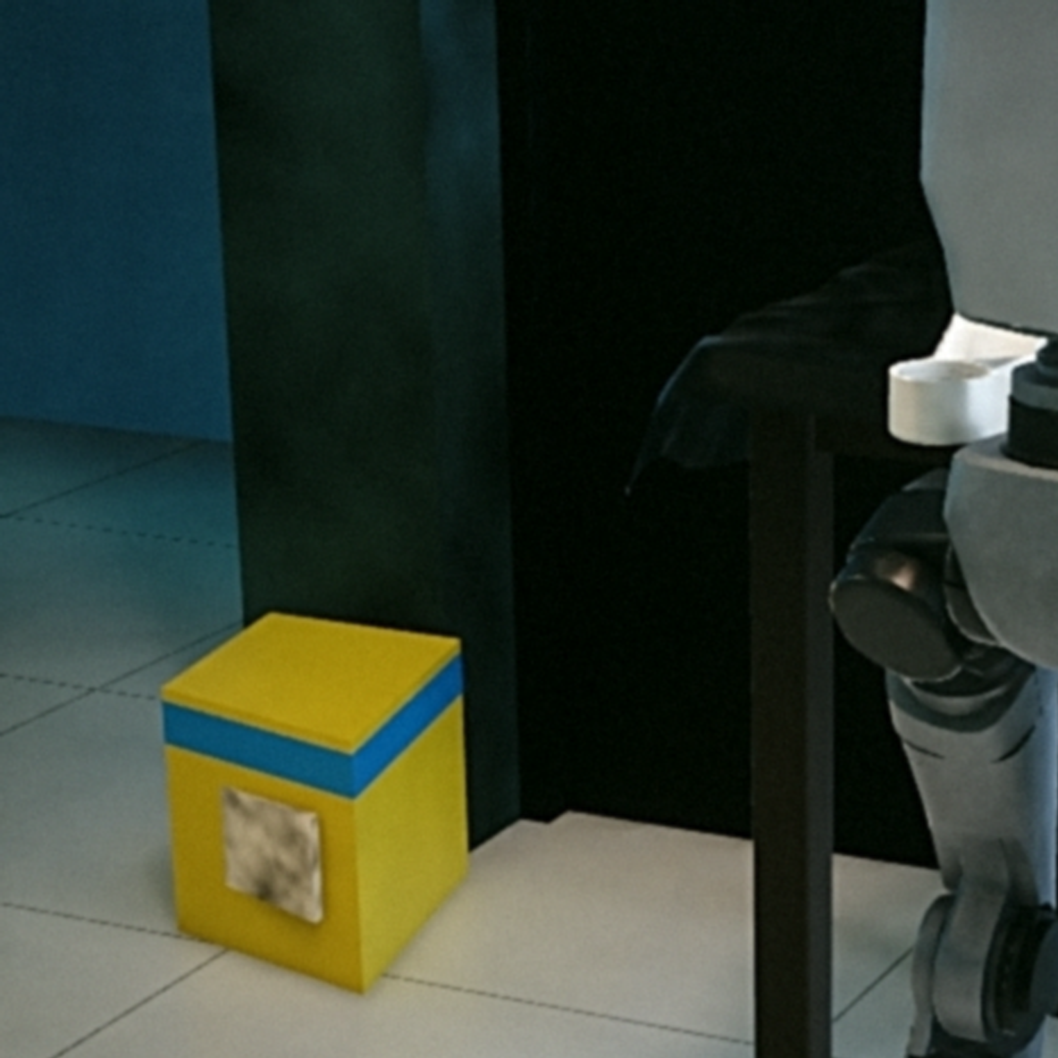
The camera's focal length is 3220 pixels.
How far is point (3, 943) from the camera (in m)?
3.052
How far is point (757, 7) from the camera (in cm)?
304.7
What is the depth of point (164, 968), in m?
2.996
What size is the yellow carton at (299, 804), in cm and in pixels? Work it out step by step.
Real size ≈ 29.4 cm
Edge pixels: (170, 808), (464, 799)
Apparent size = √((464 − 170)² + (808 − 799)²) = 294 px
